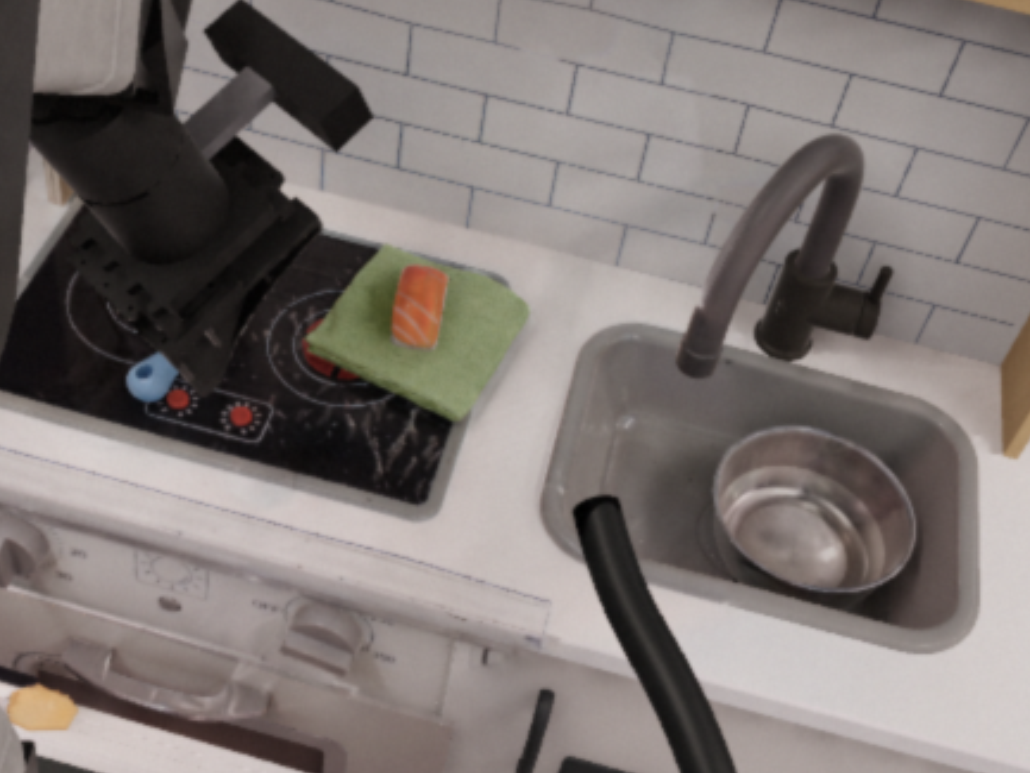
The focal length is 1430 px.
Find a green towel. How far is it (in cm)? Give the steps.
Location: (479, 298)
Opposite edges: (347, 289), (499, 365)
Size in the image = √((499 - 347)² + (365 - 289)²) = 170 px
True size ≈ 10.6 cm
Distance from the camera = focal length · true size / size in the image = 1430 · 10.6 / 170 = 89.2 cm
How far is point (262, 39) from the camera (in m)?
0.688
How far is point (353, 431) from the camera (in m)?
0.807
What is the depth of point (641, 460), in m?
0.909
